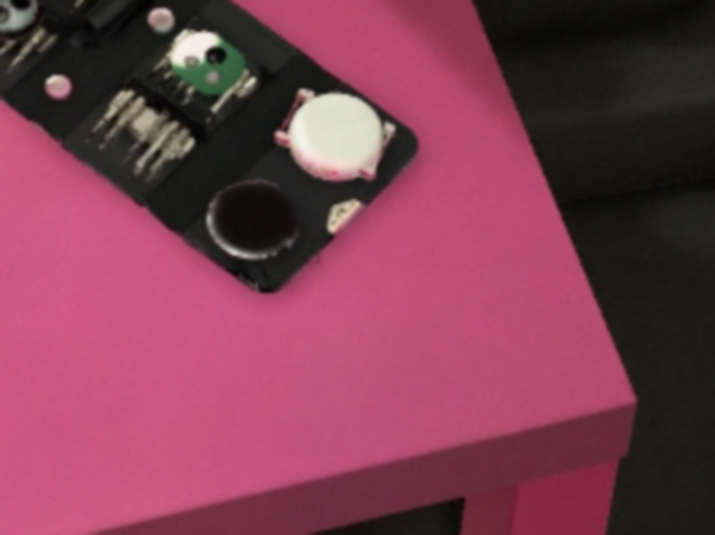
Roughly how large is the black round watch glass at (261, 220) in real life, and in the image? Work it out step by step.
Real size ≈ 4.0 cm
Opposite edges: (207, 220), (300, 220)
Size in the image = 300 - 207 = 93 px
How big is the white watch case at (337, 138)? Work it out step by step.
Real size ≈ 4.5 cm
Opposite edges: (287, 113), (378, 158)
Size in the image = √((378 - 287)² + (158 - 113)²) = 102 px
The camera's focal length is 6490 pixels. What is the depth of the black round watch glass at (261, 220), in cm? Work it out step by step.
Depth = focal length · real size / size in the image = 6490 · 4.0 / 93 = 279.1 cm
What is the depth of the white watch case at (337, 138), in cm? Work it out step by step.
Depth = focal length · real size / size in the image = 6490 · 4.5 / 102 = 286.3 cm
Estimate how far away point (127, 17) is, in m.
2.89
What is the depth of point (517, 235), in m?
2.82
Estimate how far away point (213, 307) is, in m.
2.81
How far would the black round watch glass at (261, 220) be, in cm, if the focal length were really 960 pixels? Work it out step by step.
Depth = focal length · real size / size in the image = 960 · 4.0 / 93 = 41.3 cm
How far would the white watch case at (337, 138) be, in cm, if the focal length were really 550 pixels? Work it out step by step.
Depth = focal length · real size / size in the image = 550 · 4.5 / 102 = 24.3 cm
